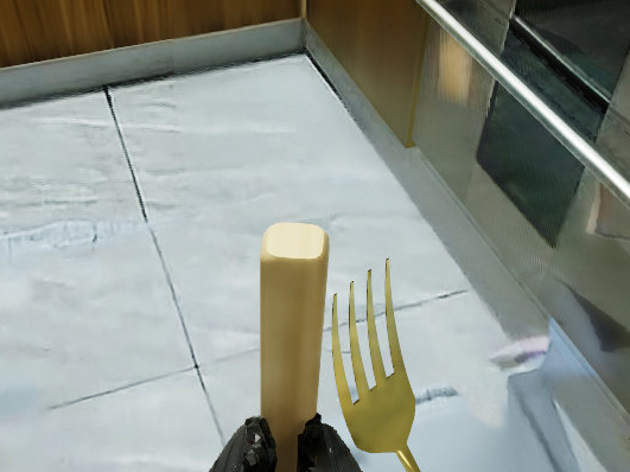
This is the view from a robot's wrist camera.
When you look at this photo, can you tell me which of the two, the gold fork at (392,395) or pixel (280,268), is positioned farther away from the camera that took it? the gold fork at (392,395)
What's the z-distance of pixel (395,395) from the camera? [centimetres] 22 centimetres
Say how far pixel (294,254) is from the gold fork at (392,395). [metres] 0.16 metres
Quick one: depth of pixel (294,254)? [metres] 0.07 metres
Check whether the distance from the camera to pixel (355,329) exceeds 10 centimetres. yes
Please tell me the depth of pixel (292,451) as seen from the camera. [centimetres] 9 centimetres
